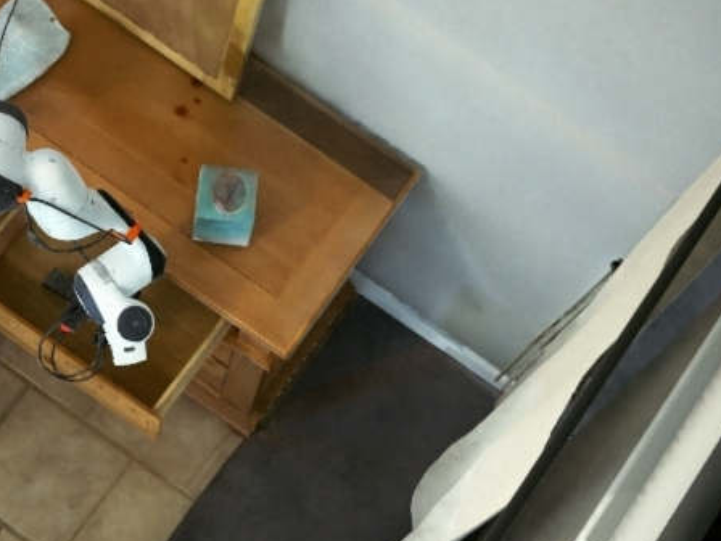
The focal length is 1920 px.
1. Calculate the distance from pixel x=197, y=443 to the teal tissue box at x=222, y=197. Give it in meters. Just the number.
1.03
2. Out of the teal tissue box at x=222, y=197 and pixel x=691, y=454, which is closer in?
pixel x=691, y=454
3. Calculate the distance from pixel x=691, y=454 to pixel x=66, y=5. Give it in meters. Just the number.
2.07
4. Measure the straight-line distance from pixel x=78, y=227 to pixel x=102, y=424. Give it in meters. Just the number.
1.26
5. does pixel x=78, y=227 sit closer to the lens than pixel x=675, y=0 does
Answer yes or no.
no
6. Report the depth value at pixel x=66, y=5. Give it in meters. Just the number.
3.99
